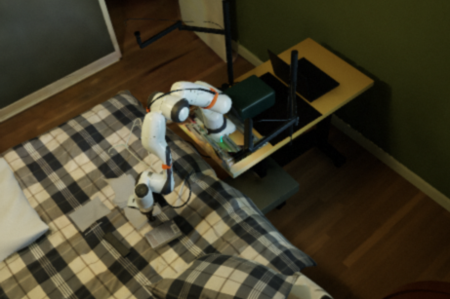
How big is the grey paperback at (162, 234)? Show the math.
Physical span: about 17.1 cm
Opposite edges: (149, 242), (177, 226)
Span in the image = sqrt((177 - 149)^2 + (242 - 226)^2) = 32 px
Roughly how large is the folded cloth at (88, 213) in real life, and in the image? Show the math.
Physical span: about 18.9 cm
Opposite edges: (75, 223), (104, 203)
Span in the image = sqrt((104 - 75)^2 + (223 - 203)^2) = 35 px
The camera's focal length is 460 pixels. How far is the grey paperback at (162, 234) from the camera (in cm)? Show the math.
Depth = focal length * physical span / span in the image = 460 * 17.1 / 32 = 245.8 cm
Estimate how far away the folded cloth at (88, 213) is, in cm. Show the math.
Depth = focal length * physical span / span in the image = 460 * 18.9 / 35 = 248.4 cm
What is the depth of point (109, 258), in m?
2.435
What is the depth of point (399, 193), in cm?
338.5
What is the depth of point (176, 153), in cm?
284.0
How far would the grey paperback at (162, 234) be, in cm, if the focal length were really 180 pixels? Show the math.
Depth = focal length * physical span / span in the image = 180 * 17.1 / 32 = 96.2 cm
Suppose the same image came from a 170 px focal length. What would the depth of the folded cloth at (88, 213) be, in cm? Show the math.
Depth = focal length * physical span / span in the image = 170 * 18.9 / 35 = 91.8 cm
